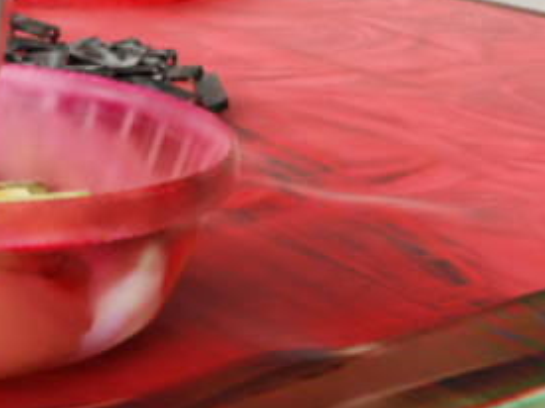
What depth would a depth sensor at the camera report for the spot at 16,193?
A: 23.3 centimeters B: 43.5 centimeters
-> B
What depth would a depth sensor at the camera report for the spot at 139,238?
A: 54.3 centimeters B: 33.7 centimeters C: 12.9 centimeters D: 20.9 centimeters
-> B
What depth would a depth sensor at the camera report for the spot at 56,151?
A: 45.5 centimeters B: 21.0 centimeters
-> A
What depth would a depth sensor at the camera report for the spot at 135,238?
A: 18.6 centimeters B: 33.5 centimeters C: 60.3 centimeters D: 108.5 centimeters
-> B
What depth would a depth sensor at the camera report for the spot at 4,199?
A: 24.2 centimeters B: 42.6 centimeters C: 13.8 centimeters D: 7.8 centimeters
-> B
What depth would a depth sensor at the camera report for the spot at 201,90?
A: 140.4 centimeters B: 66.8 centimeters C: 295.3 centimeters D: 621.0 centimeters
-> B
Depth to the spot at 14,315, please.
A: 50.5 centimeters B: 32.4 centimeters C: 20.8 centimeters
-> B
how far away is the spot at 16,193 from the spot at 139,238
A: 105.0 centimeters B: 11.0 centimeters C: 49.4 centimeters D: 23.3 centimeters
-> B
